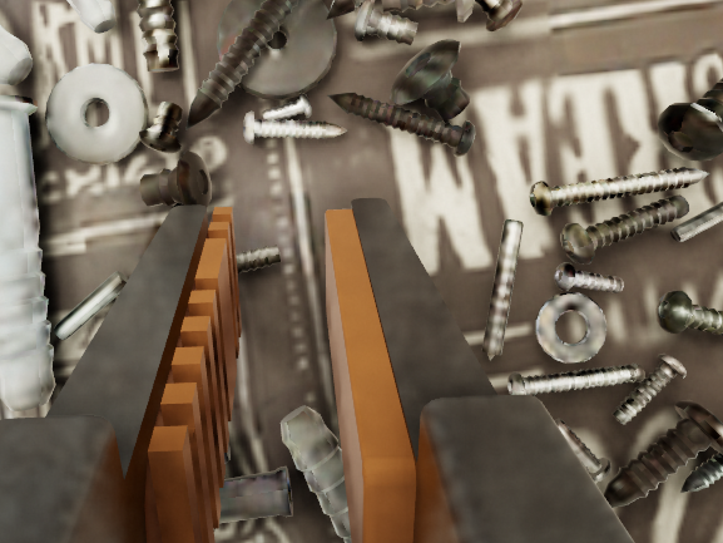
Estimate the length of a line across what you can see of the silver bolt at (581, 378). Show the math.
Real span ≈ 1.8 cm
Endpoints: (507, 385), (645, 373)
Span in the image = √((645 - 507)² + (385 - 373)²) = 139 px
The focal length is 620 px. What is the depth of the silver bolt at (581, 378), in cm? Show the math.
Distance = focal length · real span / span in the image = 620 · 1.8 / 139 = 8.0 cm
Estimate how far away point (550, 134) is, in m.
0.086
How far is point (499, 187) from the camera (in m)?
0.086
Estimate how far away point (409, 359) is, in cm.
4.3
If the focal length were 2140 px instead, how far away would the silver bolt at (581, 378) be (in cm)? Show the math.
Distance = focal length · real span / span in the image = 2140 · 1.8 / 139 = 27.7 cm
